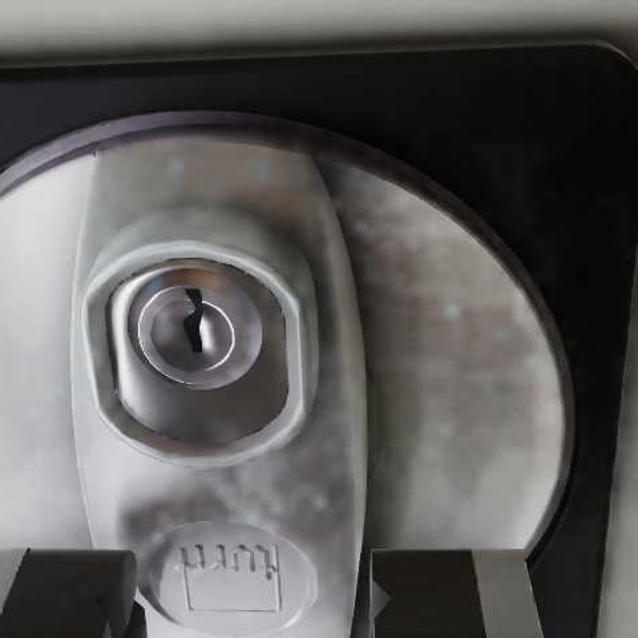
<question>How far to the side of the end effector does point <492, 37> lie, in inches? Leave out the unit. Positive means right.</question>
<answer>+0.9</answer>
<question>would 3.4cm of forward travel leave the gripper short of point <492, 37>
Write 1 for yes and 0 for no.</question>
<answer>0</answer>
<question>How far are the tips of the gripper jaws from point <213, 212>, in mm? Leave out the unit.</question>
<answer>39</answer>
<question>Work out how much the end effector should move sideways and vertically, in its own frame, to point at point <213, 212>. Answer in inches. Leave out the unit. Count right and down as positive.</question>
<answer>(-0.1, -1.5)</answer>
